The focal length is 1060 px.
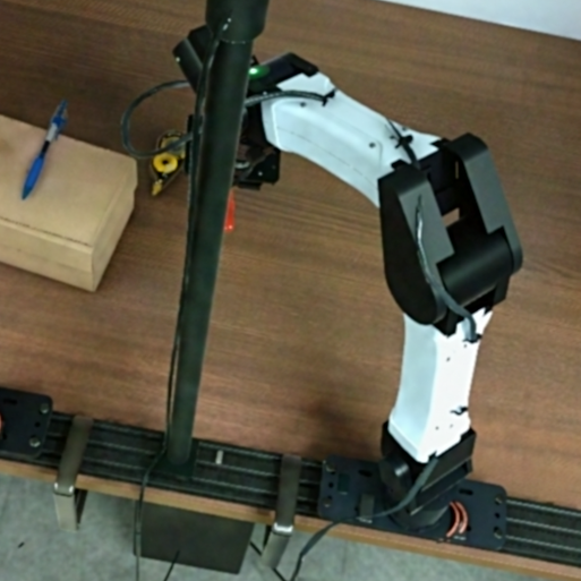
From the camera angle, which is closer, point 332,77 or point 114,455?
point 114,455

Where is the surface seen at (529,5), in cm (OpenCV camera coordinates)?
(34.3, -41.0, 152.3)

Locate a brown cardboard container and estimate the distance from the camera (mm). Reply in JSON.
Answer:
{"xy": [90, 184], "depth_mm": 1203}

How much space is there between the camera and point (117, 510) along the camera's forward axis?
1.872 meters

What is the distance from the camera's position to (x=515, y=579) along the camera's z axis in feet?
6.254

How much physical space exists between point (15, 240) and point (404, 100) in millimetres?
583

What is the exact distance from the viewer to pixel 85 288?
4.082ft

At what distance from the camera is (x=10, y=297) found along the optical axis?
1229 mm

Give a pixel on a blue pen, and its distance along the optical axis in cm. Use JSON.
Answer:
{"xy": [32, 180], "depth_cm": 118.2}

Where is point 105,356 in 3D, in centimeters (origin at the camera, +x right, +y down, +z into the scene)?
(-21.2, 7.5, 120.7)

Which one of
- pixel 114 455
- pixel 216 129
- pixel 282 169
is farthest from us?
pixel 282 169

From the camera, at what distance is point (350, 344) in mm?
1256

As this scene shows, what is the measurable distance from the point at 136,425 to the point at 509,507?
1.375 ft

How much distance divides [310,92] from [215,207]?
234 millimetres

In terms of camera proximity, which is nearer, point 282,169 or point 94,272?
point 94,272

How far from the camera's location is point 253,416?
119.4 centimetres

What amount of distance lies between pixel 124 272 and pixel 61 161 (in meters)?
0.152

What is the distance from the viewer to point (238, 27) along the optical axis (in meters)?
0.544

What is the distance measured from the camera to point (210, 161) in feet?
2.144
